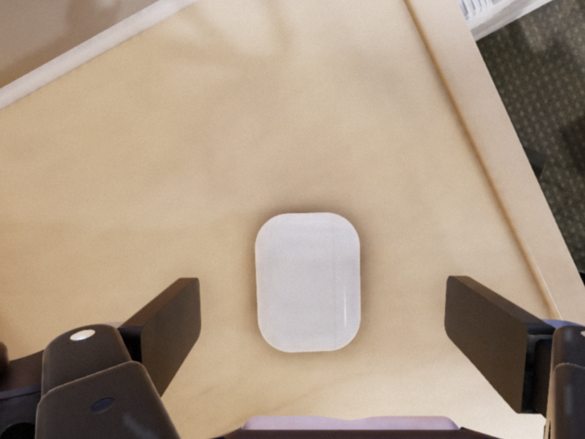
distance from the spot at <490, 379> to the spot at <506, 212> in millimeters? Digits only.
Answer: 86
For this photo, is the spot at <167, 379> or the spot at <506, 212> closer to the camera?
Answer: spot at <167, 379>
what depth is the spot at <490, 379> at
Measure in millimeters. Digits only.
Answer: 76
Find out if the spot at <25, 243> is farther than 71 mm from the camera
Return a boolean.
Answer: True
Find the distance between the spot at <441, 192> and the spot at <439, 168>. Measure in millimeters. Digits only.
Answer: 11
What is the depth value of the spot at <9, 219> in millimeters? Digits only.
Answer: 138
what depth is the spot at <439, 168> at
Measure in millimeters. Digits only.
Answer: 132
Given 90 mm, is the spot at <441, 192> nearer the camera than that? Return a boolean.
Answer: False
